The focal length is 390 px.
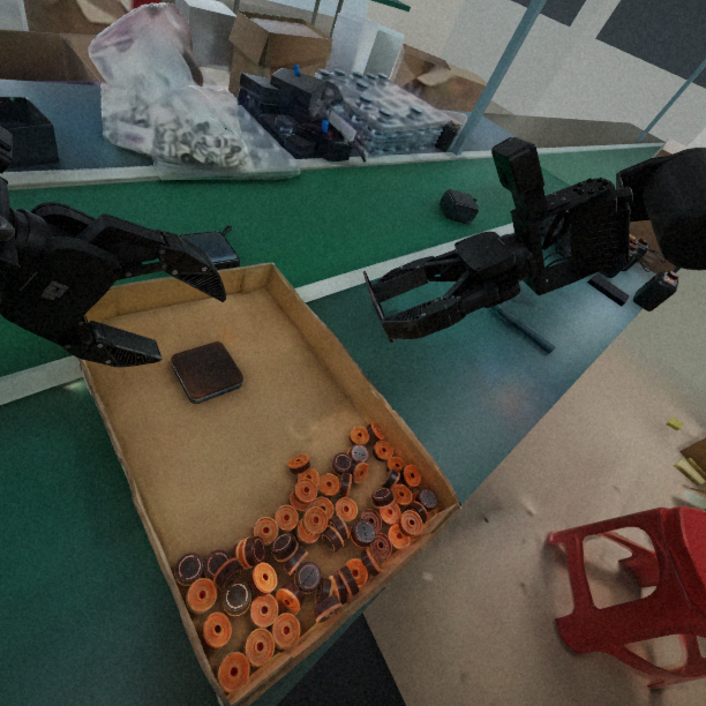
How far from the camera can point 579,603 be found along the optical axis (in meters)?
1.239

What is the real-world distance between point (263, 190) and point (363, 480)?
0.703 m

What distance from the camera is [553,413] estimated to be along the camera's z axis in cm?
190.2

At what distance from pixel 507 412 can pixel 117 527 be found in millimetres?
588

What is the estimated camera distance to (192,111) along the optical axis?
812mm

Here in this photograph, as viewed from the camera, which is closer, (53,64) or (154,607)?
(154,607)

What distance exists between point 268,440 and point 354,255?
19.46 inches

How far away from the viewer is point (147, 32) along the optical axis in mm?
745

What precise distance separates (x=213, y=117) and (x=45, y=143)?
35.7 cm

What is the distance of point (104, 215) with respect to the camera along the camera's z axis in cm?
25.9

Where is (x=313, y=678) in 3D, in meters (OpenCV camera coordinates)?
(-0.078, 0.602, 0.765)

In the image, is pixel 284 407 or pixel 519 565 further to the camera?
pixel 519 565

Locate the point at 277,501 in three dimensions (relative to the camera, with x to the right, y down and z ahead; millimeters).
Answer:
(-88, 169, 456)

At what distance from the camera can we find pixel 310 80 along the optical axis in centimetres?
118.9

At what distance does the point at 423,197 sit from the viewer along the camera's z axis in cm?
118.1

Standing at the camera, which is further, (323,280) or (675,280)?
(675,280)

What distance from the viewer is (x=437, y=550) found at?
4.210ft
